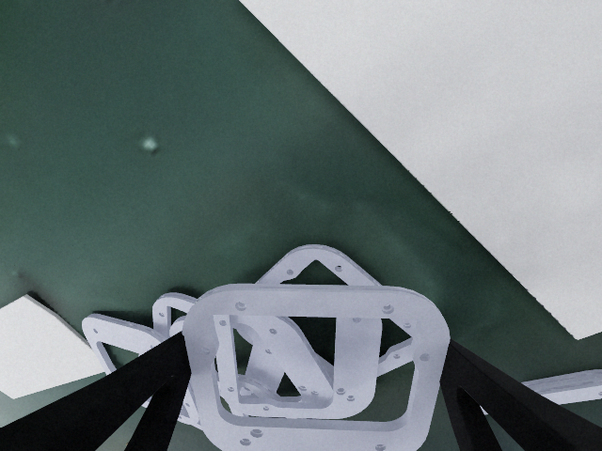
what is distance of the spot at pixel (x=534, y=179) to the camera 4.0 inches
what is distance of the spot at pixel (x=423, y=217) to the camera 4.7 inches
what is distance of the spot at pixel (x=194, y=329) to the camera 3.8 inches
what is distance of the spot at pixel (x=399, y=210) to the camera 4.7 inches
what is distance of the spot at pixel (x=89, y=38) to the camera 4.4 inches
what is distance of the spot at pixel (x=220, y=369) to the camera 6.4 inches
